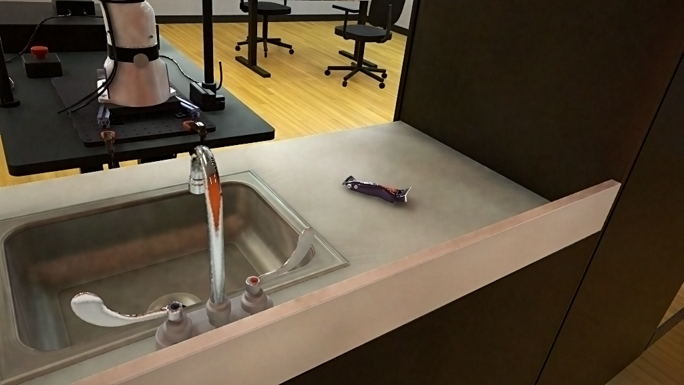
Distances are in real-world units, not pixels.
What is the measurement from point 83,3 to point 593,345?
1971mm

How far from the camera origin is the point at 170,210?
3.002 ft

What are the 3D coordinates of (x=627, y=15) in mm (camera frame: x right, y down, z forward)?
(501, -310, 840)

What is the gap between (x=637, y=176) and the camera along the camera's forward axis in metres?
0.937

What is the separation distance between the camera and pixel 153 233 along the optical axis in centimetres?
91.3

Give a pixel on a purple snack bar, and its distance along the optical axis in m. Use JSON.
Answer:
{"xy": [371, 187], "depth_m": 0.965}

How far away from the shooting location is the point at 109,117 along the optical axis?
1.117 m

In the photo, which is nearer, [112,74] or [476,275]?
[476,275]

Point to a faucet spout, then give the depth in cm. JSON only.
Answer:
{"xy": [200, 158], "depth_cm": 52.2}

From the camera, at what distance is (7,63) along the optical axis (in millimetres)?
1433

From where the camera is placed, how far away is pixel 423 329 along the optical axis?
0.711 m

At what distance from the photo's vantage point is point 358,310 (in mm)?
589

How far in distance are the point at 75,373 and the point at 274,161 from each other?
2.002ft

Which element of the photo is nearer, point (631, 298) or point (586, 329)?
point (586, 329)

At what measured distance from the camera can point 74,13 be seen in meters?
1.664

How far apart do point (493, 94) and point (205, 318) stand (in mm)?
817

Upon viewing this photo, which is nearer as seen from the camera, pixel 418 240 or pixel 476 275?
pixel 476 275

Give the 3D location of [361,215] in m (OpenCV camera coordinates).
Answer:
(0.036, 0.044, 0.906)

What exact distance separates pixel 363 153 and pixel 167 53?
998 millimetres

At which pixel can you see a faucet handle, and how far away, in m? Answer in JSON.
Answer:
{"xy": [99, 314], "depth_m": 0.523}
